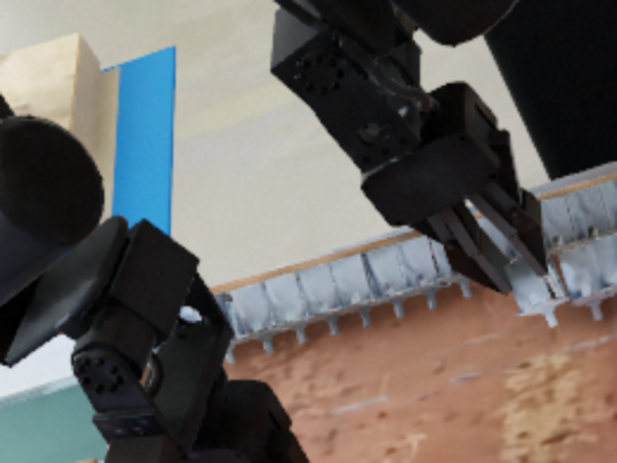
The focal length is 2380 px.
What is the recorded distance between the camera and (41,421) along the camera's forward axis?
6.016 ft

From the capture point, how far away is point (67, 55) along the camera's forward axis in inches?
86.07

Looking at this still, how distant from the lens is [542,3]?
6.393 ft

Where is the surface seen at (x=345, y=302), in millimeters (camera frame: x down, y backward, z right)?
(47, -1588, 25)

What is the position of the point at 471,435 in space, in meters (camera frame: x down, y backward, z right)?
(0.127, -1.488, 0.101)

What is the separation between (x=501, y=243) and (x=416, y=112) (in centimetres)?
17.9

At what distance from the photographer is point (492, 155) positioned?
1433 millimetres

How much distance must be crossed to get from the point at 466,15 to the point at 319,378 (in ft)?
1.112

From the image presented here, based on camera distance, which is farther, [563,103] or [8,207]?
[563,103]

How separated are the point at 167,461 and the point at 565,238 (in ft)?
1.204

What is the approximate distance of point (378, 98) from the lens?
137.5 centimetres

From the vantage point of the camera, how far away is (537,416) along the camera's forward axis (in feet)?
4.845

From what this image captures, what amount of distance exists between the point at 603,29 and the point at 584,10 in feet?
0.087

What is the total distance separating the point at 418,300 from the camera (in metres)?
1.601

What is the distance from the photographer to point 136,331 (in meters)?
1.289

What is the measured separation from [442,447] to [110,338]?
296 millimetres

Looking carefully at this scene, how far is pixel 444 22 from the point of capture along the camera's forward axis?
1.344 m

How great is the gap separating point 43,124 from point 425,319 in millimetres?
397

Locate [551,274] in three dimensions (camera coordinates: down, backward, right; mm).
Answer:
(27, -1521, 155)
